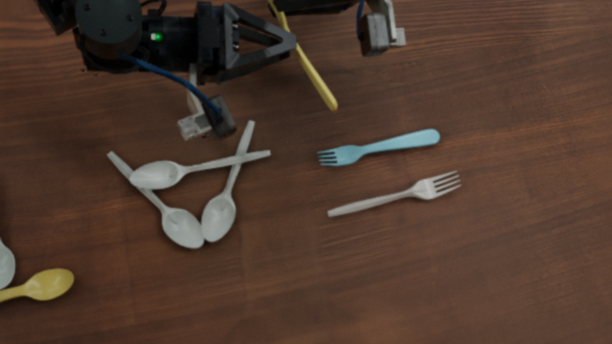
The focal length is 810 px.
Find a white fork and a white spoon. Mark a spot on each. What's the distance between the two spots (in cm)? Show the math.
White fork: pixel (427, 185), depth ≈ 101.4 cm
White spoon: pixel (149, 171), depth ≈ 97.6 cm
Difference in the image plane ≈ 33.6 cm
Depth difference = 101.4 − 97.6 = 3.8 cm
Distance = √(difference in the image plane² + depth difference²) = √(33.6² + 3.8²) = 33.8 cm
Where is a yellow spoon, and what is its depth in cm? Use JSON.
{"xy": [35, 286], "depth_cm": 90.8}
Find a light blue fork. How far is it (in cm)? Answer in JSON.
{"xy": [349, 154], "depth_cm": 101.8}
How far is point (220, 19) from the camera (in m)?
0.814
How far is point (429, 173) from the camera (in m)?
1.026
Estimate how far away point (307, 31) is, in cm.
108.4
